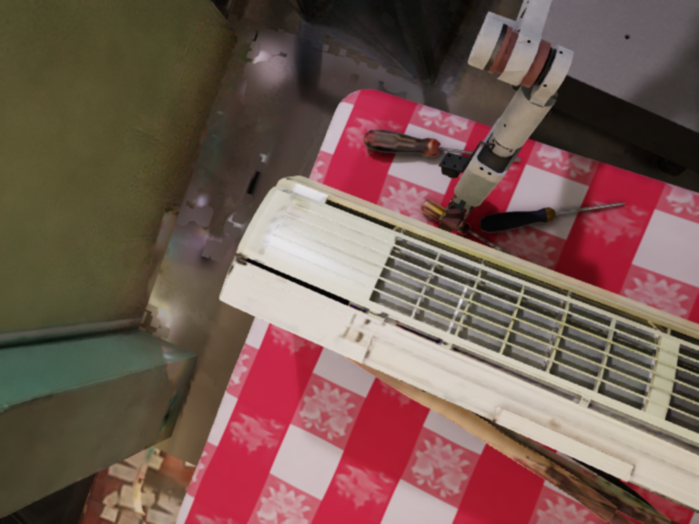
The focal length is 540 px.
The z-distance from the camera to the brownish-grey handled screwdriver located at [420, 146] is 84.1 centimeters.
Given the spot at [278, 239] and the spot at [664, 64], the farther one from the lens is the spot at [664, 64].
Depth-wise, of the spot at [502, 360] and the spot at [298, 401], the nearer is the spot at [502, 360].
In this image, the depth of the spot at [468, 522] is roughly 81.3 centimeters.
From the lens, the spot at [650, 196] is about 79.8 centimeters away.
